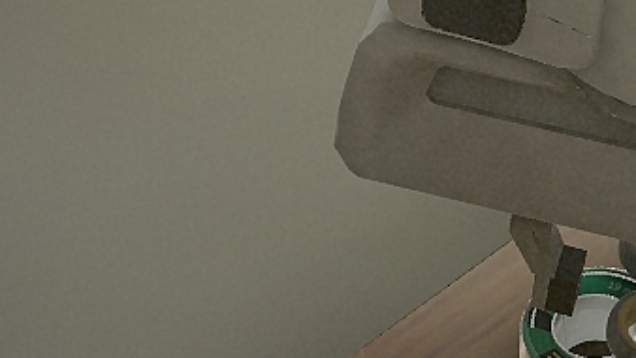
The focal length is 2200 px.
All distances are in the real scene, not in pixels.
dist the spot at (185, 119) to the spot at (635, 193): 1.50 m.
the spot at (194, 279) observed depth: 2.02 m.
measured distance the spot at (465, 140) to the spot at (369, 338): 1.26 m.
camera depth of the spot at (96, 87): 2.22 m.
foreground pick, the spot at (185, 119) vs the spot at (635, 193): The spot at (635, 193).
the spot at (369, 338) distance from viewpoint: 1.95 m.
